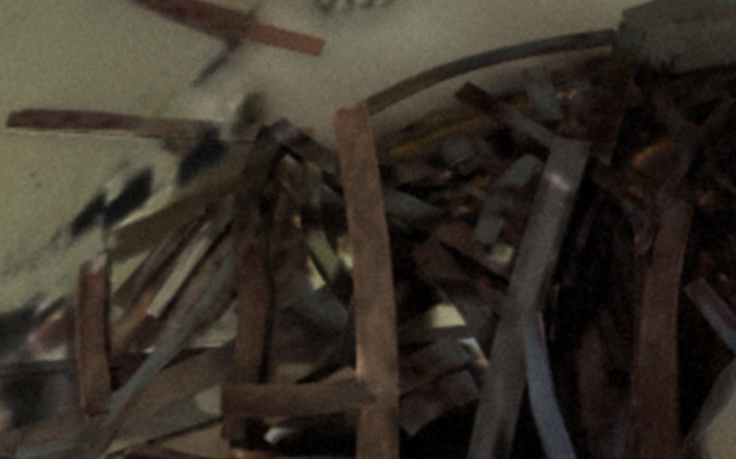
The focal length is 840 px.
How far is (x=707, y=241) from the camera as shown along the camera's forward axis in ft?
0.800

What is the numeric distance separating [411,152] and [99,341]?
11.5cm

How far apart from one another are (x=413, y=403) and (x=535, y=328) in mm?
36

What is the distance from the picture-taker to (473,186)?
0.267 m

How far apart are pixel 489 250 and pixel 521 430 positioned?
4.9 centimetres

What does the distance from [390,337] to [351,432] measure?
3.9cm

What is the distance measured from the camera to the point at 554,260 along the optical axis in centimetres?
21.6

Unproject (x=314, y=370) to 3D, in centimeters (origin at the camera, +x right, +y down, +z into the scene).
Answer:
(-1.6, 4.1, 24.6)

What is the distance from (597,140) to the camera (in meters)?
0.235

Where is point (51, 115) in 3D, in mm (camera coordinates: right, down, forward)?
(-113, -41, 296)

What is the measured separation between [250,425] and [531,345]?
8.6 centimetres

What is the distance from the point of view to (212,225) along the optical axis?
26.9cm

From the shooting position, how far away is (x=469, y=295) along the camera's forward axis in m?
0.224

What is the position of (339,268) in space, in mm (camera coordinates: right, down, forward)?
(-8, 11, 249)

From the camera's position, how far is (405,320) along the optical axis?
254mm

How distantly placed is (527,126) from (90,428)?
15.0 cm

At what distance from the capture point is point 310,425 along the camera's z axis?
0.725ft

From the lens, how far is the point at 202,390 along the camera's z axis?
24.3 cm
